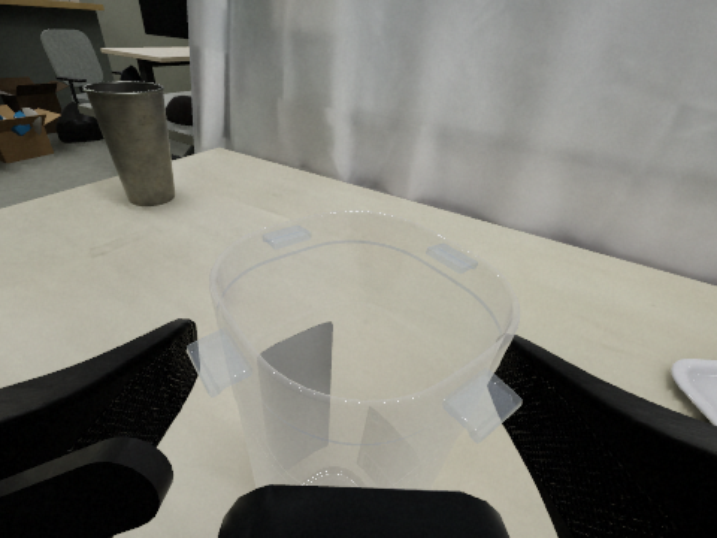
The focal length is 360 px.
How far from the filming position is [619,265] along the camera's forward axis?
0.459 m

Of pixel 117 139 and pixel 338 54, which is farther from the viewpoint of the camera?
pixel 338 54

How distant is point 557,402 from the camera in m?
0.089

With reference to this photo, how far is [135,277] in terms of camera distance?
1.144 feet

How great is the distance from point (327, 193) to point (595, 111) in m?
0.354

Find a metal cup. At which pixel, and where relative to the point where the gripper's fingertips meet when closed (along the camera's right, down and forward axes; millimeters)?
(123,108), offset (-267, -213, 277)

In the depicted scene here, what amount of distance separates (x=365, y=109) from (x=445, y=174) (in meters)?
0.157

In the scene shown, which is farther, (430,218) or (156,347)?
(430,218)

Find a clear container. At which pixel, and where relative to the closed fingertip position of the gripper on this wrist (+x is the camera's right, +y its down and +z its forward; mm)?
(387,339), offset (17, 3, 35)

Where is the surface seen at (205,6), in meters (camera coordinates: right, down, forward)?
(-0.247, -0.421, 0.558)

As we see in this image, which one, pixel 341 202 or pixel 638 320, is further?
pixel 341 202

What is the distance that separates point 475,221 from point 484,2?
263 mm

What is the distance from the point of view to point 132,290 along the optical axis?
332 millimetres

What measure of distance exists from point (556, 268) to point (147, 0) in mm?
1027

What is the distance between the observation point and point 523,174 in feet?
1.613

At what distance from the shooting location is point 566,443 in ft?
0.279

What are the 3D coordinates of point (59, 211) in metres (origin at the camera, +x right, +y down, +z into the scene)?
(-0.392, -0.076, 0.443)

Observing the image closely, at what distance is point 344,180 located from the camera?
626 millimetres

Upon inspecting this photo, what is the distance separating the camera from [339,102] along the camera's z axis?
56.6 cm
